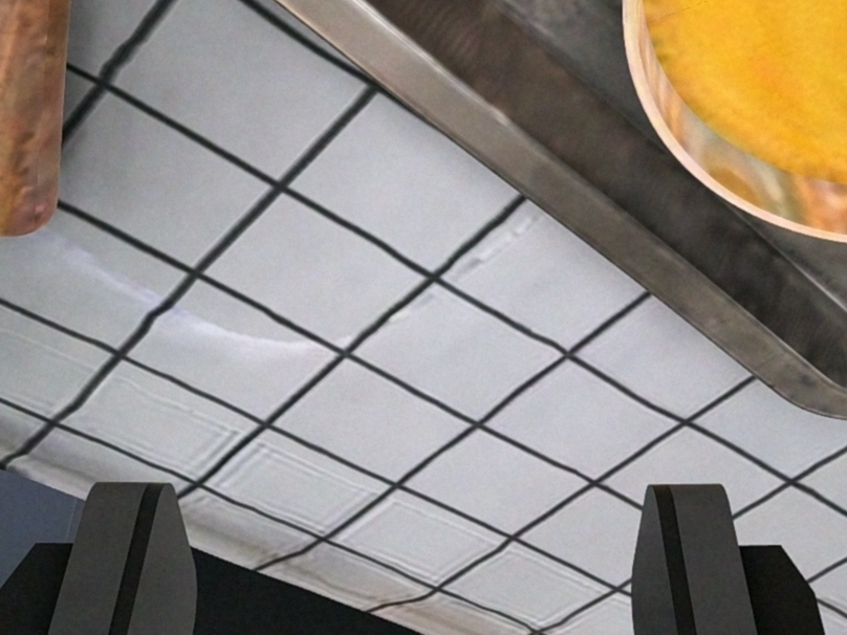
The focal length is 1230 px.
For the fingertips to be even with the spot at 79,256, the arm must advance 16.0 cm.
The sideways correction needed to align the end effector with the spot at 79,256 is 9.1 cm to the left.
